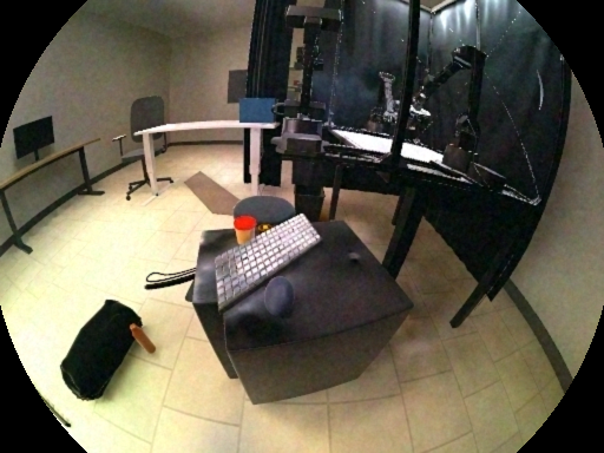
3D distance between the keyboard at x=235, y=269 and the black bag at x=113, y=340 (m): 0.70
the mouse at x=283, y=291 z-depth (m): 0.41
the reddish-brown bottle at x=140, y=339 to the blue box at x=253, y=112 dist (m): 1.89
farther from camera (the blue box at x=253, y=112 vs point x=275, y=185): point x=275, y=185
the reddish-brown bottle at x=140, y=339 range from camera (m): 0.59
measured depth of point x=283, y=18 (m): 1.43
